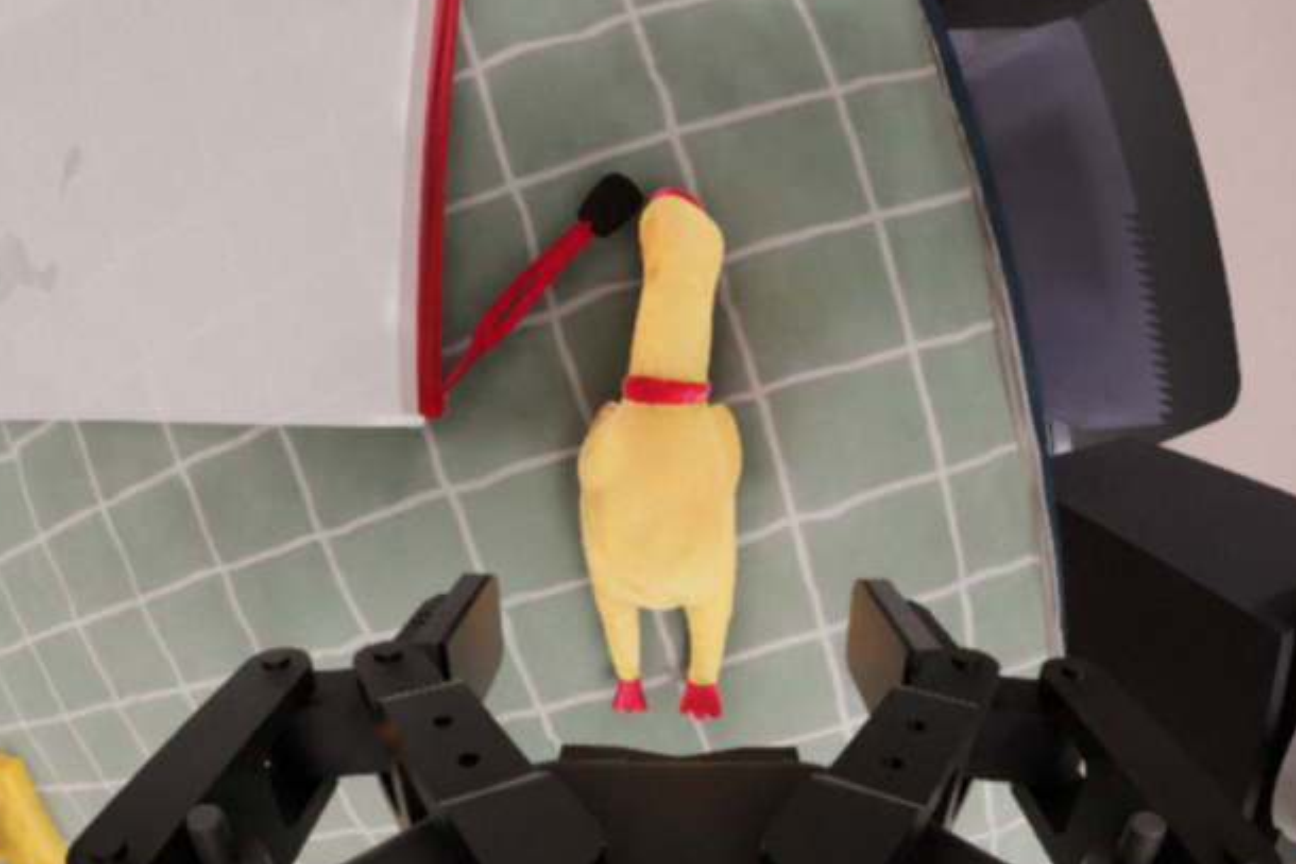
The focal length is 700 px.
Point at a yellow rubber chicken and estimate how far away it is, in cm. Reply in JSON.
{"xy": [674, 531], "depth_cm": 17.5}
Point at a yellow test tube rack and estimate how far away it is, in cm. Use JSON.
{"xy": [1, 816], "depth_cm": 22.8}
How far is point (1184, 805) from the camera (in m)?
0.06
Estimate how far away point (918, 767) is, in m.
0.07
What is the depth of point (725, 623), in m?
0.20
